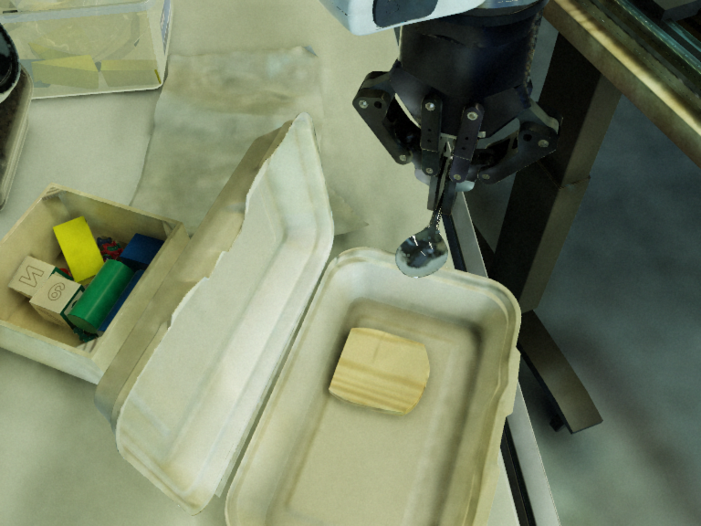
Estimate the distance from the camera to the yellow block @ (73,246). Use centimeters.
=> The depth is 53.5 cm.
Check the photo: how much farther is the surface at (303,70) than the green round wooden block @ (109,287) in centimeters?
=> The surface at (303,70) sits 19.2 cm further back.
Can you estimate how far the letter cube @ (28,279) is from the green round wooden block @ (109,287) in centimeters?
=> I'd say 7.0 cm.
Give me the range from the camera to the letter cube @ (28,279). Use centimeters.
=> Roughly 50.8 cm from the viewpoint.
